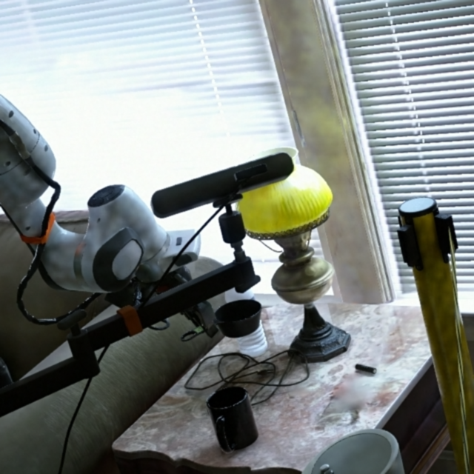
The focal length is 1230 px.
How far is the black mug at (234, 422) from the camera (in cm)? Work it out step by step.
Physical size ≈ 12.3 cm
Edge pixels: (223, 388), (242, 448)
Apparent size = √((242 - 223)² + (448 - 388)²) = 63 px
Distance = focal length × physical size / apparent size = 1230 × 12.3 / 63 = 240.1 cm
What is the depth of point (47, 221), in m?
2.016
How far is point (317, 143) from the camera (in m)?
2.781
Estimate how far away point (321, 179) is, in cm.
250.9
